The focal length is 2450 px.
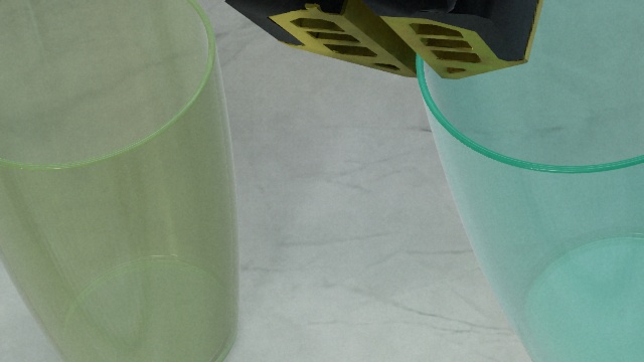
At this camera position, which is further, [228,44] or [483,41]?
[228,44]

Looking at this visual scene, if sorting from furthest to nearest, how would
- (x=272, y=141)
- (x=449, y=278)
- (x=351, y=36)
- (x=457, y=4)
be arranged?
(x=272, y=141) > (x=449, y=278) > (x=351, y=36) > (x=457, y=4)

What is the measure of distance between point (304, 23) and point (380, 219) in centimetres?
24.8

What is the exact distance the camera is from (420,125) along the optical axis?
31.46 inches

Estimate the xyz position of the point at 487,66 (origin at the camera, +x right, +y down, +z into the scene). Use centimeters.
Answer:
(3.7, -2.5, 54.3)

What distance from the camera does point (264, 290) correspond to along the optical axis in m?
0.76

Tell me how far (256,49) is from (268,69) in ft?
0.04

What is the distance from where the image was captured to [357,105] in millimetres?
809

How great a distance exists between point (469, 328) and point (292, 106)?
0.382 ft

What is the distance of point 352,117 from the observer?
80.6 cm

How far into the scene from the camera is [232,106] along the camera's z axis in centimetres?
81.7

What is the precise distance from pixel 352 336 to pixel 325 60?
0.402ft

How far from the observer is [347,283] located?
29.76 inches

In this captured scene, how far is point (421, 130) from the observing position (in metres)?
0.80

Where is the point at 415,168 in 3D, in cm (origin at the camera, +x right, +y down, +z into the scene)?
(3.0, -0.4, 78.6)

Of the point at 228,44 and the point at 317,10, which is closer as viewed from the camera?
the point at 317,10

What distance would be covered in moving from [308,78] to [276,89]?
1.2 cm

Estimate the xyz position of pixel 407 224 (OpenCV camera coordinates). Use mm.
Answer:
(27, 14, 769)

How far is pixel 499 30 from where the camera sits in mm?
505

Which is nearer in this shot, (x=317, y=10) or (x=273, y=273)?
(x=317, y=10)

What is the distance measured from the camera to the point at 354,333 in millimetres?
742

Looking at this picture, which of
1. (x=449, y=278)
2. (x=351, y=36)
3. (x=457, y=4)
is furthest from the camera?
(x=449, y=278)

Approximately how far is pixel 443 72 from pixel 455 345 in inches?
7.57
